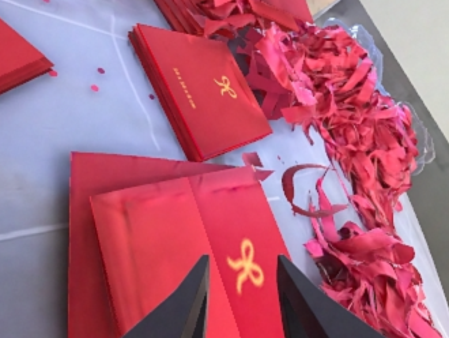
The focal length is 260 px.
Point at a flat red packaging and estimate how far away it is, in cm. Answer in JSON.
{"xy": [229, 123], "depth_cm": 27.4}
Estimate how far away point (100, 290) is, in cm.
12.7
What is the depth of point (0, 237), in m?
0.126
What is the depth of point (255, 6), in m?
0.359
